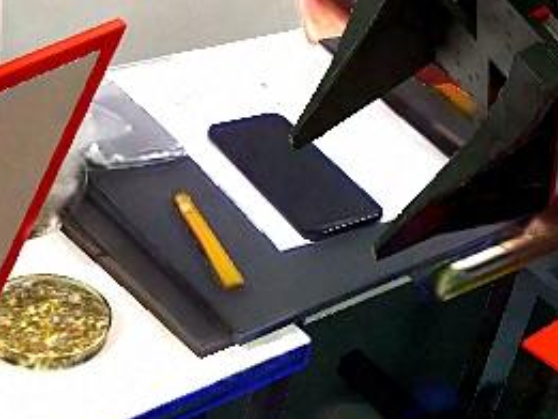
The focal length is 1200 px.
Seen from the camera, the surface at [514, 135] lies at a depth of 17.8 in.
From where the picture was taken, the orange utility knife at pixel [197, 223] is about 36.8 in away.
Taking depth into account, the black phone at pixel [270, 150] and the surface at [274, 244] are 4.9 in apart.
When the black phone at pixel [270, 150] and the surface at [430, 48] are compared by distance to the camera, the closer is the surface at [430, 48].
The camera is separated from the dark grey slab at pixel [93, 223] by 36.9 in.
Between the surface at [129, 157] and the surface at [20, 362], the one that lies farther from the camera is the surface at [129, 157].
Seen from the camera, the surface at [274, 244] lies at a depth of 36.9 in.
